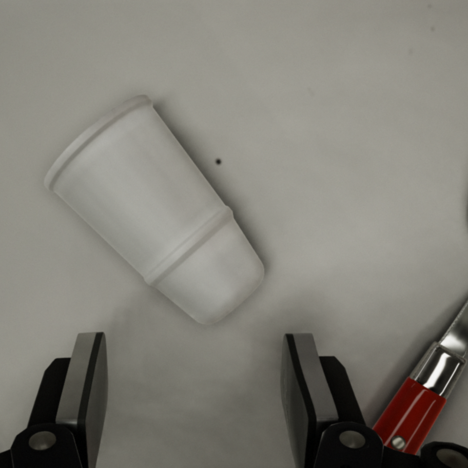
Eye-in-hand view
To point the jaws dead-on at the spot at pixel x=423, y=155, how much should they move horizontally and vertically in the tool frame, in centimetres? Leave out the unit. Use signs: + is right and up. Answer: (7.8, 3.3)
To point the jaws dead-on at the spot at pixel x=131, y=118, how much should they move horizontally and vertically in the tool frame, in centimetres? Leave out the unit. Count right and up as positive. Answer: (-1.9, 5.0)
To point the jaws dead-on at the spot at pixel x=143, y=228, how much should they move horizontally and vertically in the tool frame, in centimetres? Leave out the unit. Count right and up as positive. Answer: (-1.5, 1.9)
How much more must the gripper move forward for its fingers to be level with the spot at pixel x=131, y=118, in centimetres? Leave out the unit. Answer: 5.5
